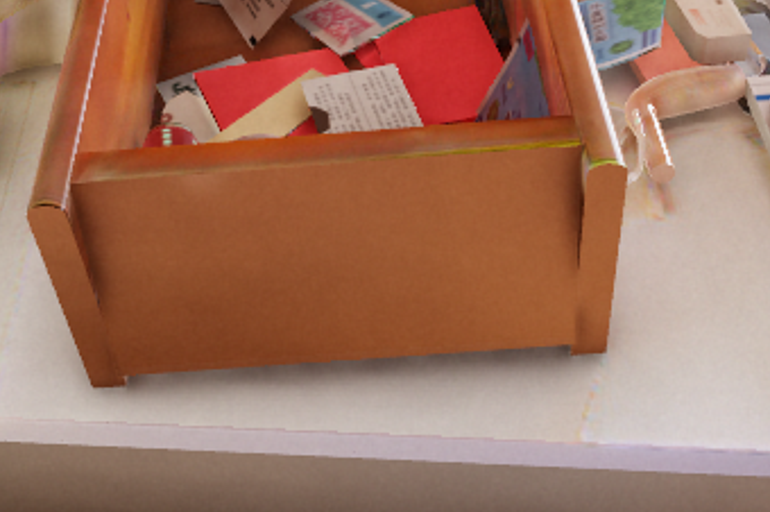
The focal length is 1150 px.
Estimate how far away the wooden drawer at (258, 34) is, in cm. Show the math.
Physical size: about 23.6 cm
Endpoints: (65, 48), (579, 12)
Size in the image = sqrt((579 - 65)^2 + (48 - 12)^2) = 515 px
Distance = focal length * physical size / size in the image = 1150 * 23.6 / 515 = 52.7 cm
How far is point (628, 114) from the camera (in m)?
0.62
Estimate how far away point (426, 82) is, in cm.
64.1
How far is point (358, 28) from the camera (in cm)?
67.6
